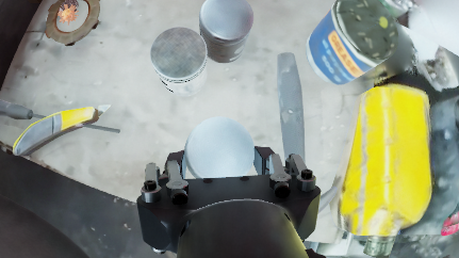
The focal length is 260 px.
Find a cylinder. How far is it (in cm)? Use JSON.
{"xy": [170, 54], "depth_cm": 23.9}
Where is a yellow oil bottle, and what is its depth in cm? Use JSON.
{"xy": [379, 189], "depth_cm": 24.5}
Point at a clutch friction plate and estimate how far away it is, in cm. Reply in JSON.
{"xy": [80, 34], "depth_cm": 32.1}
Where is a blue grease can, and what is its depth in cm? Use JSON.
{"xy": [338, 36], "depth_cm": 23.1}
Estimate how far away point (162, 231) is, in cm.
10.4
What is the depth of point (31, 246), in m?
0.229
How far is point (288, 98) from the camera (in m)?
0.276
